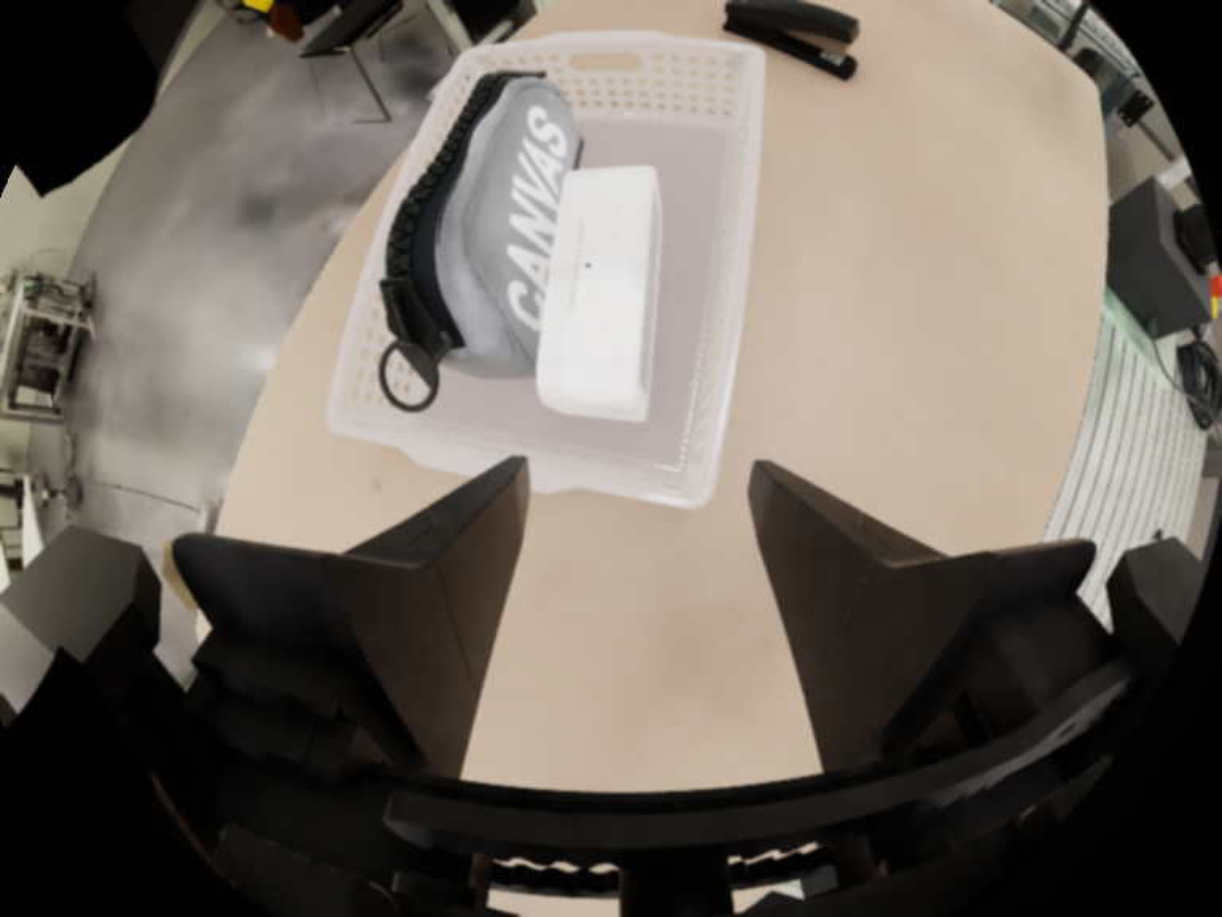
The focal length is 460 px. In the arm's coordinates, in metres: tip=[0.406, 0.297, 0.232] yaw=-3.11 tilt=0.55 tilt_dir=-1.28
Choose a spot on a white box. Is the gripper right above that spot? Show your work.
White box: pixel (575, 343)
Spot straight below the gripper: (664, 477)
Gap right in the picture ≈ -0.039 m
Gap up in the picture ≈ 0.060 m
Picture right, in the arm's axes = (cos(yaw), sin(yaw)) = (cos(-3.11), sin(-3.11)) = (-1.000, -0.032)
Picture up, in the arm's axes = (-sin(yaw), cos(yaw)) = (0.032, -1.000)
Move = gap right × picture right + gap up × picture up = -0.039 × (-1.000, -0.032) + 0.060 × (0.032, -1.000) = (0.041, -0.059) m
Target = tip + move = (0.406, 0.297) + (0.041, -0.059) = (0.447, 0.238) m
Distance to move = √(0.041² + (-0.059)²) = 0.072 m
Lined up (within 0.02 m)? 0.072 ≥ 0.02, so no
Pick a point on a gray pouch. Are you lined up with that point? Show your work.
Gray pouch: pixel (476, 268)
Spot straight below the gripper: (664, 477)
Gap right in the picture ≈ -0.092 m
Gap up in the picture ≈ 0.105 m
Picture right, in the arm's axes = (cos(yaw), sin(yaw)) = (cos(-3.11), sin(-3.11)) = (-1.000, -0.032)
Picture up, in the arm's axes = (-sin(yaw), cos(yaw)) = (0.032, -1.000)
Move = gap right × picture right + gap up × picture up = -0.092 × (-1.000, -0.032) + 0.105 × (0.032, -1.000) = (0.095, -0.102) m
Target = tip + move = (0.406, 0.297) + (0.095, -0.102) = (0.501, 0.195) m
Distance to move = √(0.095² + (-0.102)²) = 0.139 m
Lined up (within 0.02 m)? 0.139 ≥ 0.02, so no
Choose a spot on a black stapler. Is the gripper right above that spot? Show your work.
Black stapler: pixel (809, 24)
Spot straight below the gripper: (664, 477)
Gap right in the picture ≈ 0.127 m
Gap up in the picture ≈ 0.355 m
Picture right, in the arm's axes = (cos(yaw), sin(yaw)) = (cos(-3.11), sin(-3.11)) = (-1.000, -0.032)
Picture up, in the arm's axes = (-sin(yaw), cos(yaw)) = (0.032, -1.000)
Move = gap right × picture right + gap up × picture up = 0.127 × (-1.000, -0.032) + 0.355 × (0.032, -1.000) = (-0.116, -0.359) m
Target = tip + move = (0.406, 0.297) + (-0.116, -0.359) = (0.290, -0.062) m
Distance to move = √((-0.116)² + (-0.359)²) = 0.377 m
Lined up (within 0.02 m)? 0.377 ≥ 0.02, so no
